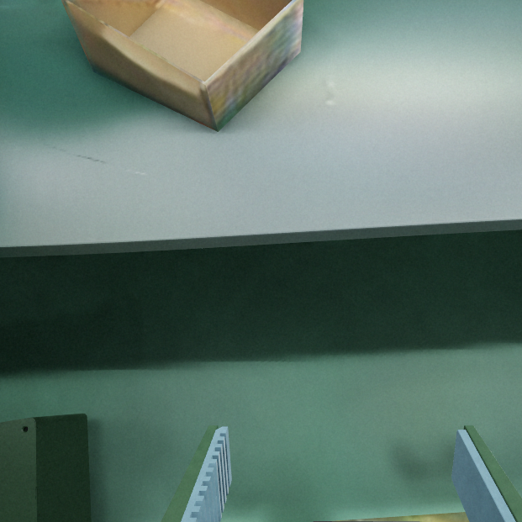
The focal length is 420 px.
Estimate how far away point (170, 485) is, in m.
1.025
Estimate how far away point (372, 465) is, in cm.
103.8
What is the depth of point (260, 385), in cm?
108.1
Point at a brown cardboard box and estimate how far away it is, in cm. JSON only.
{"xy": [214, 48], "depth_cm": 52.7}
